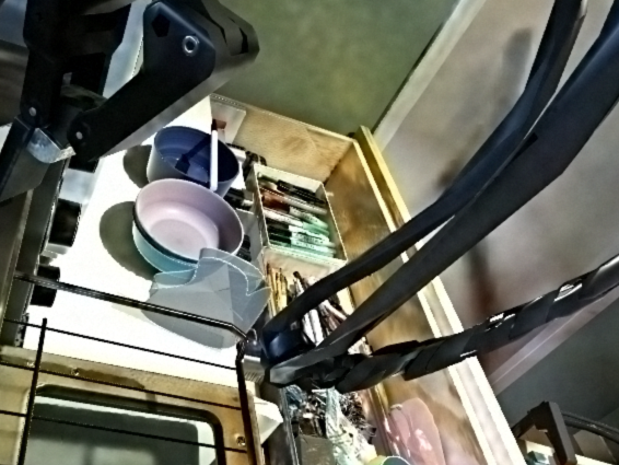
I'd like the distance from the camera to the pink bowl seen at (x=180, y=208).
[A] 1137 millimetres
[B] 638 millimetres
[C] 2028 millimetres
B
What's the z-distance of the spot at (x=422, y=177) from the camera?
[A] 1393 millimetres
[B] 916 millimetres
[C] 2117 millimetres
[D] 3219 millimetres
A
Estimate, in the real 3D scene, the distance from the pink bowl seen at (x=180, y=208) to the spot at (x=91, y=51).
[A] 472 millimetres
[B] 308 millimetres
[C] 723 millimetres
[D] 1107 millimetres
A
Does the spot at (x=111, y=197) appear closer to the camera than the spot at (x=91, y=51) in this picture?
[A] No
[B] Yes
A
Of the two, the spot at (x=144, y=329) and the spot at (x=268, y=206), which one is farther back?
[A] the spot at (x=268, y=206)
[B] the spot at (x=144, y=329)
A
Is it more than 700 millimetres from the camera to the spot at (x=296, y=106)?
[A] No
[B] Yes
B
